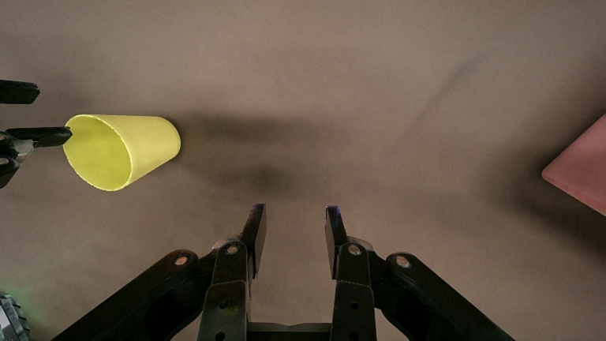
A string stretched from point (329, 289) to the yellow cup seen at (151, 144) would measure 30.0 cm.
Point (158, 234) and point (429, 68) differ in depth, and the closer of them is point (429, 68).
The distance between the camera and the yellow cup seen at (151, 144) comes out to 23.5 cm.
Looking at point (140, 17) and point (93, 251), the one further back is point (93, 251).
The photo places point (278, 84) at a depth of 24.7 cm.
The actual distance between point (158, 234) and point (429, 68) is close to 42.7 cm.
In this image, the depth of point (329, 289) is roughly 33.1 cm.
